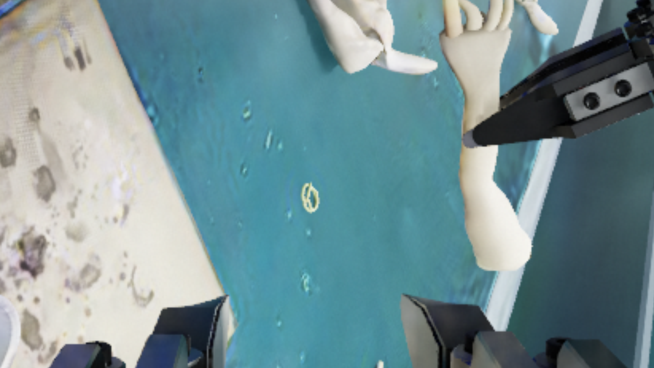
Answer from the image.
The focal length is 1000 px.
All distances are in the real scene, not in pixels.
distance the spot at pixel (646, 257) to the spot at pixel (613, 367): 1.4m.
closest to lens, the spot at pixel (66, 212) or the spot at pixel (646, 257): The spot at pixel (66, 212).
lens-to-spot at pixel (637, 188) distance: 1.5m.
